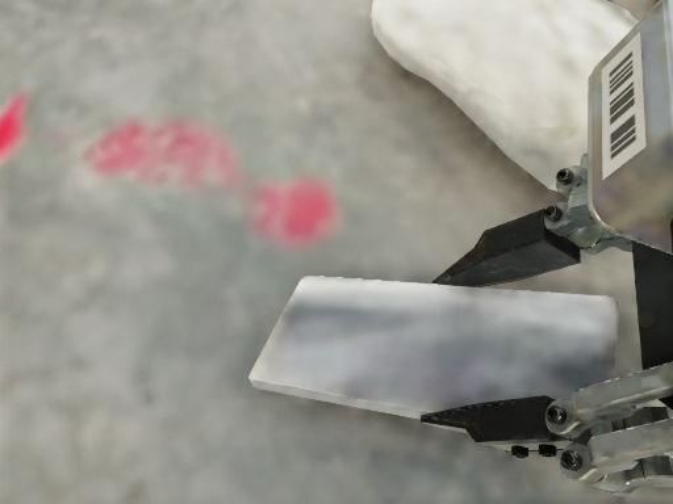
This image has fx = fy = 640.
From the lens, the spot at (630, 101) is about 4.6 inches away.
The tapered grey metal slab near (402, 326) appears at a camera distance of 9.6 inches.
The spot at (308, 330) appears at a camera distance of 9.6 inches.
